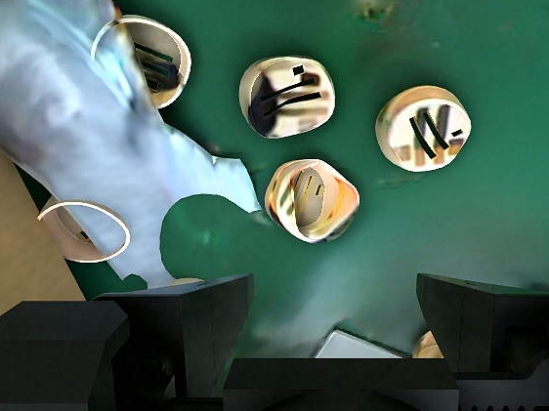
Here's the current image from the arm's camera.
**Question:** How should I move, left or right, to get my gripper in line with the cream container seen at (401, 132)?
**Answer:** right

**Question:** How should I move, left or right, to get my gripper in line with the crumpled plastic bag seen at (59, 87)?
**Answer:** left

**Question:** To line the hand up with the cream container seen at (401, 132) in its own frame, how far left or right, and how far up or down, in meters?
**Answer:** 0.043 m right, 0.062 m up

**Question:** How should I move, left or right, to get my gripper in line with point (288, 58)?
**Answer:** left

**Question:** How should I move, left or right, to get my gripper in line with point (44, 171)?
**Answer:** left

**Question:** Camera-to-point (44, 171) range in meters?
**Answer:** 0.256 m

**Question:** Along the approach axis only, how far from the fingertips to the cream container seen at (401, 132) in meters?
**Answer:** 0.082 m

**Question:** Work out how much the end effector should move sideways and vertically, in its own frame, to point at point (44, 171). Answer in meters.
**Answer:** 0.181 m left, 0.038 m up

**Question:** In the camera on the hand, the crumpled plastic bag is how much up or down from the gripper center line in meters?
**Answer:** 0.090 m up

